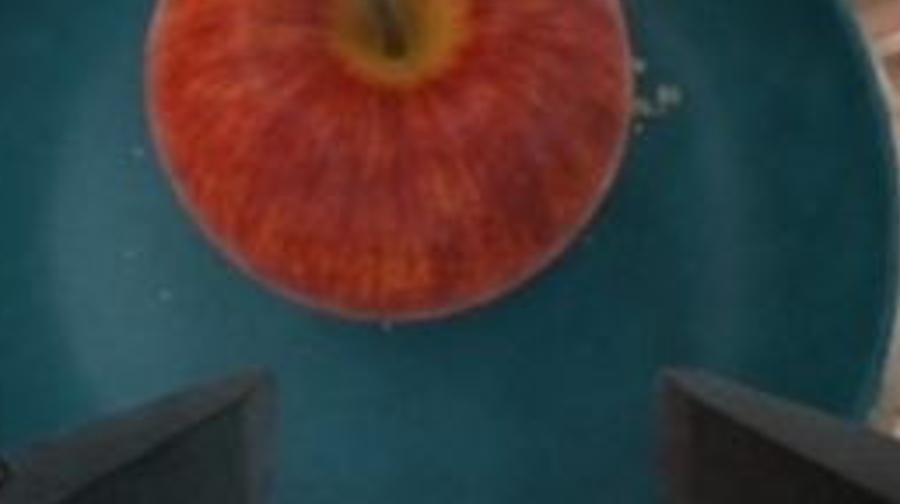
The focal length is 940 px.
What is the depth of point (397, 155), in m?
0.122
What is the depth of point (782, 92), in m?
0.200
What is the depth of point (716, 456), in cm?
7.5
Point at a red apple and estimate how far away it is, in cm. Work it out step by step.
Pixel: (372, 50)
Edges: (147, 78), (630, 78)
Apparent size = 630 - 147 = 483 px
True size ≈ 6.8 cm
Depth = focal length × true size / apparent size = 940 × 6.8 / 483 = 13.2 cm
